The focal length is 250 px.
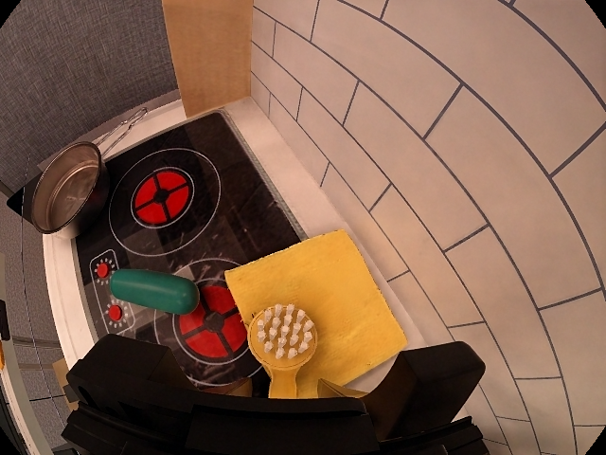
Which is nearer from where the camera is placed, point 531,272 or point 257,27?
point 531,272

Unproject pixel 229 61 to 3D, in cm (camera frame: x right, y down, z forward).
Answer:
(-7.2, -16.4, 20.1)

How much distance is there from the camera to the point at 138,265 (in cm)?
16.2

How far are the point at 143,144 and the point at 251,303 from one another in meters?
0.193

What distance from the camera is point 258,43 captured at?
0.185 metres

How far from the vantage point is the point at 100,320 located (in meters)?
0.139

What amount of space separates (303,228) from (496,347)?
16.5 cm

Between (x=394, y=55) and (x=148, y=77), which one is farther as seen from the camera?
(x=148, y=77)

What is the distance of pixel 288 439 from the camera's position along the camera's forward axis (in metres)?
0.028

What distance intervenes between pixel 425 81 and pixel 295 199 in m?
0.143

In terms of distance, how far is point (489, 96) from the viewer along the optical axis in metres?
0.065

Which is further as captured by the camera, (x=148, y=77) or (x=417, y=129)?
(x=148, y=77)

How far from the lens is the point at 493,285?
0.098 m

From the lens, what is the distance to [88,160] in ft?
0.609

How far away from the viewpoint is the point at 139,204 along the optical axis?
0.183 meters

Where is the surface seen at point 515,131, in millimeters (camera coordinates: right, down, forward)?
(77, -35, 62)

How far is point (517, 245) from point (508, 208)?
18 mm
